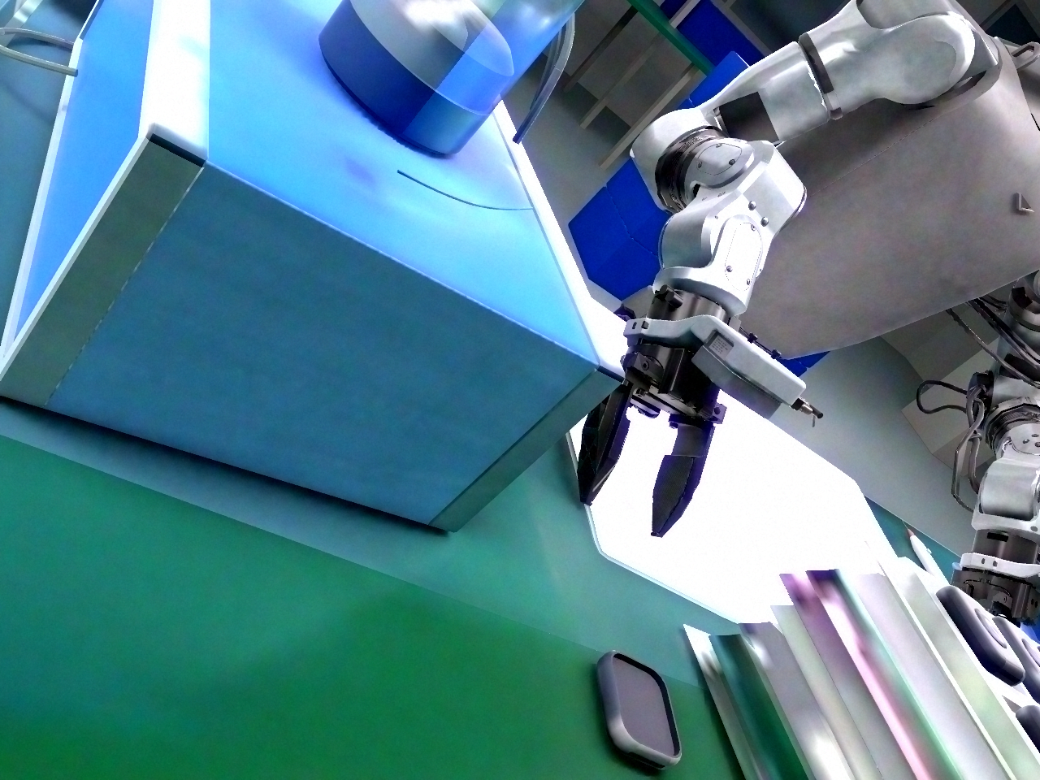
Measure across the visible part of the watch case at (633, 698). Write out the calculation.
Actual size ≈ 5.1 cm
Edges: (623, 653), (650, 766)
Size in pixels = √((650 − 623)² + (766 − 653)²) = 116 px
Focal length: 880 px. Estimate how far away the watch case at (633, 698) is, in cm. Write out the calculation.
Distance from the camera = focal length × actual size ÷ size in pixels = 880 × 5.1 ÷ 116 = 38.7 cm
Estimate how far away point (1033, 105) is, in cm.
65.8
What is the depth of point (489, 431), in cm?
35.7
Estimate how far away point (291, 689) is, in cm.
29.0
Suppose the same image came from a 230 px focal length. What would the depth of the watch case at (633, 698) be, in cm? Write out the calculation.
Distance from the camera = focal length × actual size ÷ size in pixels = 230 × 5.1 ÷ 116 = 10.1 cm
